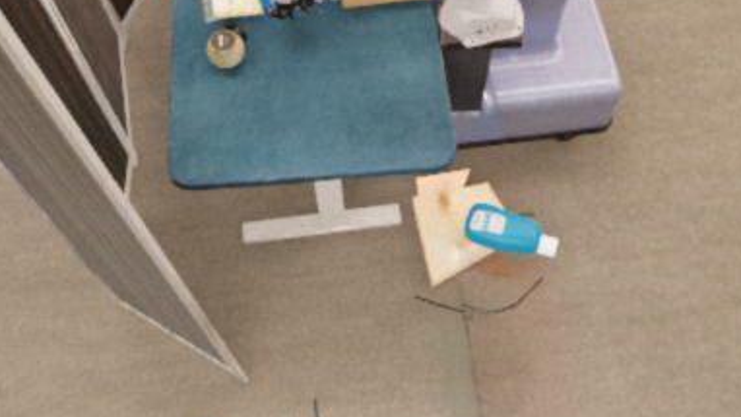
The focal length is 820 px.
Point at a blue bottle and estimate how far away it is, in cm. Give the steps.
Pixel: (499, 227)
Edge pixels: (465, 218), (556, 248)
Apparent span = √((556 - 465)² + (248 - 218)²) = 96 px
Physical span ≈ 29.7 cm
Depth = focal length × physical span / apparent span = 820 × 29.7 / 96 = 253.7 cm
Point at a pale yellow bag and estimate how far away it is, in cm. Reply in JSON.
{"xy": [231, 4], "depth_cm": 221.1}
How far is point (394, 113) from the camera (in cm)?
208.8
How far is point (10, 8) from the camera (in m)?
1.90
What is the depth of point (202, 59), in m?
2.16
